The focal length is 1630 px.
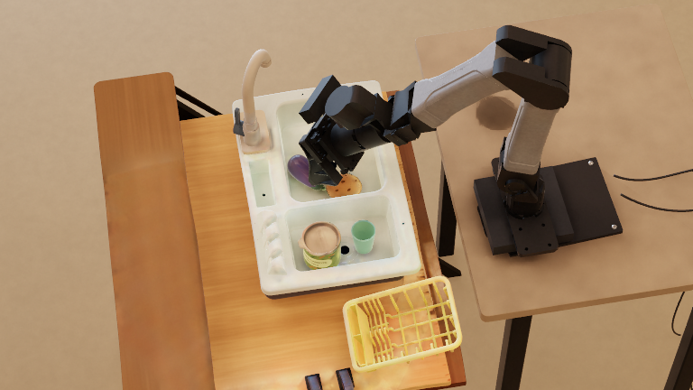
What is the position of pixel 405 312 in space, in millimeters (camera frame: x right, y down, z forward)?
(98, 194, 2684)

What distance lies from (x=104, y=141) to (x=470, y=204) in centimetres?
64.1

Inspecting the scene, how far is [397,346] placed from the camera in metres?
2.65

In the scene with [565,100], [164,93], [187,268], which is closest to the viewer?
[565,100]

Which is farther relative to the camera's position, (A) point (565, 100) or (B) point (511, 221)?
(B) point (511, 221)

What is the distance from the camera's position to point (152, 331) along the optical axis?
2574 mm

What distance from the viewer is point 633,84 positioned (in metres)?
2.96

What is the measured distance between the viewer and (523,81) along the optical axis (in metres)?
2.42

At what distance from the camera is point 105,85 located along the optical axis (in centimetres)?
283.5

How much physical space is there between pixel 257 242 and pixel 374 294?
0.694 ft

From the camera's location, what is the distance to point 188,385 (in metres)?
2.52

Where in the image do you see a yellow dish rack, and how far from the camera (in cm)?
[361,347], 264.8 cm

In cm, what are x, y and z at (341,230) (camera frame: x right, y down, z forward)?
(-0.8, 6.0, 274.7)

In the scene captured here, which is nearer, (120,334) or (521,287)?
(120,334)

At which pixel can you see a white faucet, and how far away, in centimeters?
[242,129], 274.7 centimeters

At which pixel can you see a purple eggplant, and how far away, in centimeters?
(300, 172), 277.6 centimeters

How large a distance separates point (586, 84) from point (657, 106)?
13.5 centimetres

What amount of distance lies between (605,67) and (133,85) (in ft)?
2.83

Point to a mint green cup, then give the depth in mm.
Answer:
(365, 244), 2685 mm

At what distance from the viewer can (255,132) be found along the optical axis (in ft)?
8.99

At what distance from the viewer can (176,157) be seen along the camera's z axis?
2752mm
